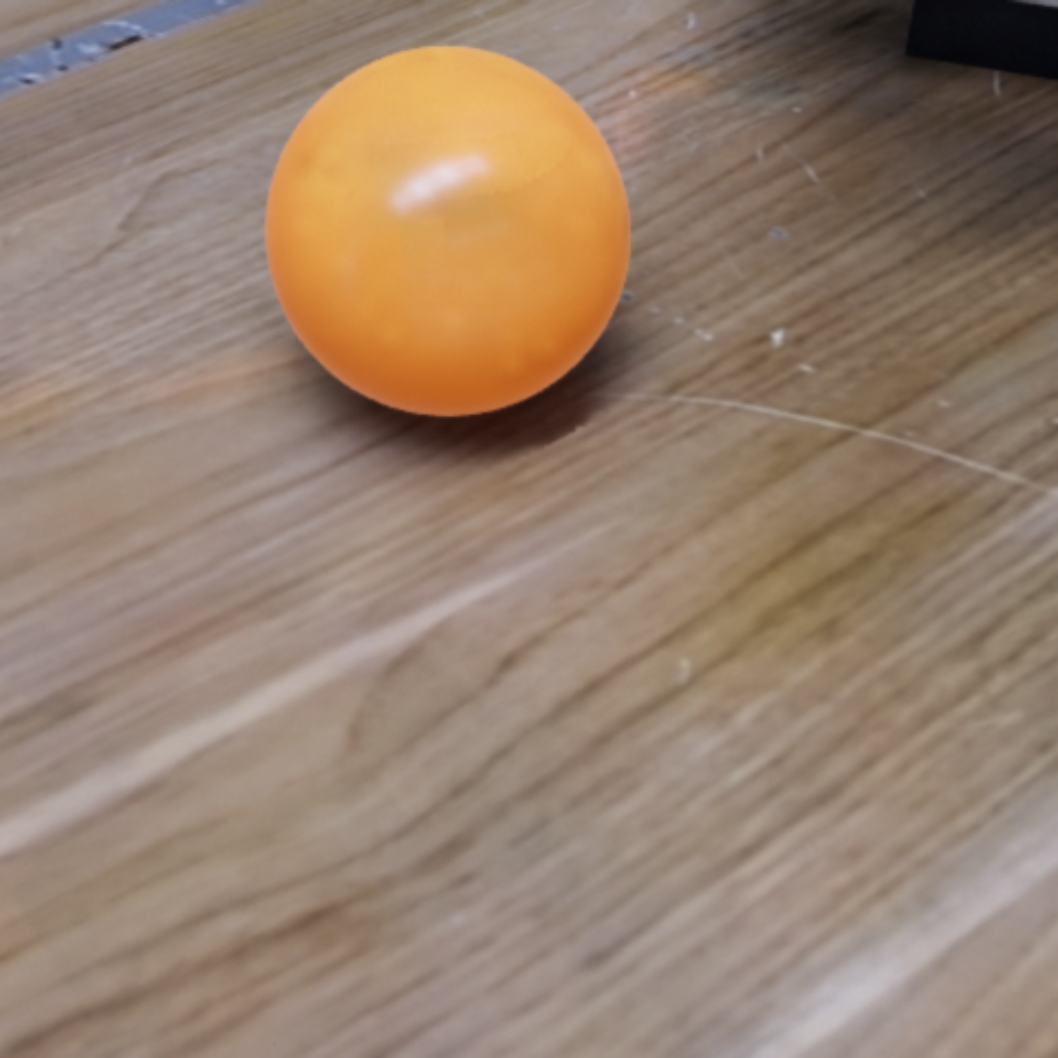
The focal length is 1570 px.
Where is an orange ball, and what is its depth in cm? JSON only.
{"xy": [395, 261], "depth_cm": 29.7}
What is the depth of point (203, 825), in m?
0.279
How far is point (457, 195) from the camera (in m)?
0.295
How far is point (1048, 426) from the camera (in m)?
0.336
